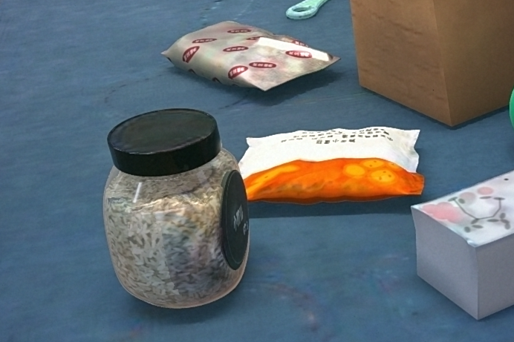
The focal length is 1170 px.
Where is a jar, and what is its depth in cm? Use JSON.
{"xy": [184, 244], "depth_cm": 64.8}
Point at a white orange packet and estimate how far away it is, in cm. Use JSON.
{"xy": [270, 176], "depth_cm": 78.4}
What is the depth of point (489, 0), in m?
0.848
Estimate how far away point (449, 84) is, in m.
0.856
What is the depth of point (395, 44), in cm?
89.1
